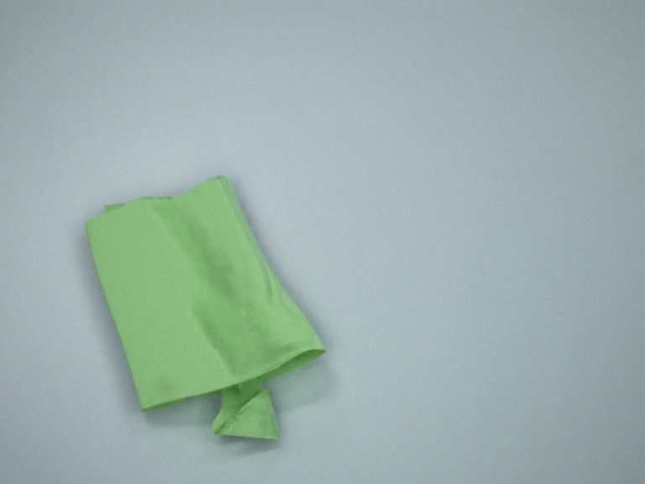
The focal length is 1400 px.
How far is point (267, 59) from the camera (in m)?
0.667
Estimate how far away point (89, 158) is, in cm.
63.6
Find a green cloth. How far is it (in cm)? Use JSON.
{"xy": [186, 302], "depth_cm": 58.6}
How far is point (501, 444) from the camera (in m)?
0.580
